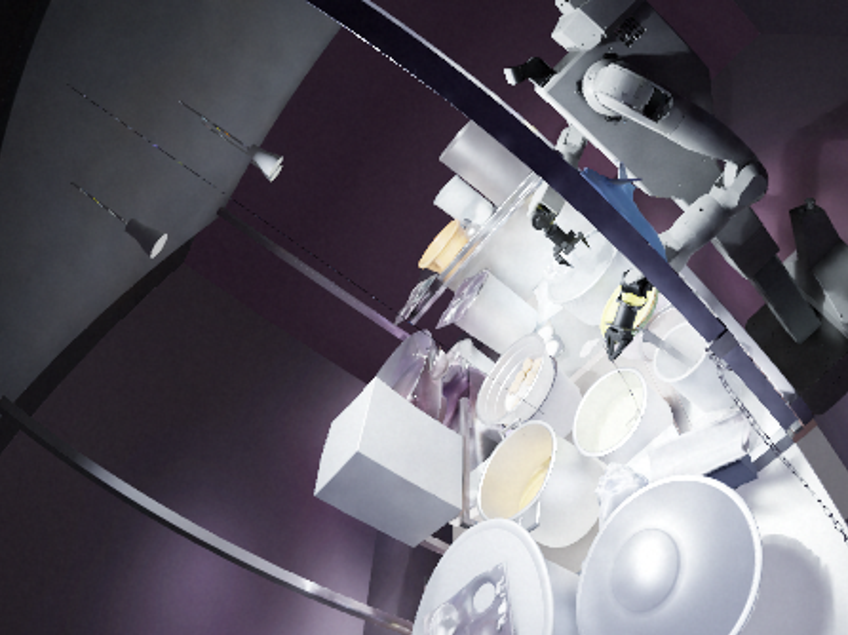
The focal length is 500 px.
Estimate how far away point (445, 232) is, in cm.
265.4
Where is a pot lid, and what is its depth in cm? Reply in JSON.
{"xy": [641, 577], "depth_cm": 81.9}
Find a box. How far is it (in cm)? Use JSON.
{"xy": [405, 462], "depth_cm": 137.3}
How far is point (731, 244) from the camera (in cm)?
137.0
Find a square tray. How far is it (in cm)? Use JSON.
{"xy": [480, 626], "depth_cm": 102.5}
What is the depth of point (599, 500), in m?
1.188
